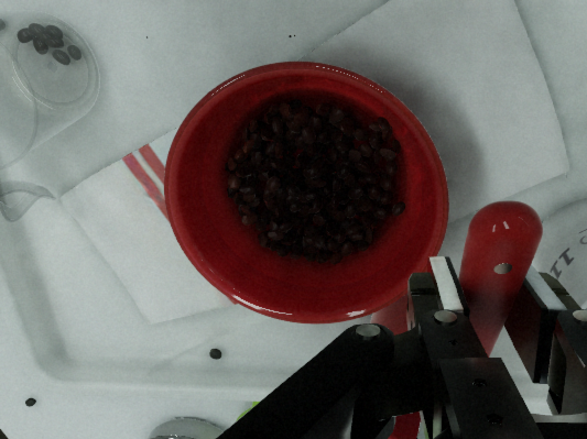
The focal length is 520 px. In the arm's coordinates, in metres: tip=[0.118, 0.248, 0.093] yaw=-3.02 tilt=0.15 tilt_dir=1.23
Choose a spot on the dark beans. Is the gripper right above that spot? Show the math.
Dark beans: pixel (322, 167)
Going straight down, the gripper lands at: (440, 126)
Offset right in the picture ≈ -0.073 m
Offset up in the picture ≈ -0.023 m
Picture right, in the arm's axes = (cos(yaw), sin(yaw)) = (cos(-3.02), sin(-3.02)) = (-0.993, -0.121)
Picture up, in the arm's axes = (-sin(yaw), cos(yaw)) = (0.121, -0.993)
Move = offset right × picture right + offset up × picture up = -0.073 × (-0.993, -0.121) + (-0.023) × (0.121, -0.993) = (0.070, 0.032) m
New position = tip + move = (0.118, 0.248) + (0.070, 0.032) = (0.188, 0.280) m
Distance to move = √(0.070² + 0.032²) = 0.077 m
Lined up (within 0.02 m)? 0.077 ≥ 0.02, so no
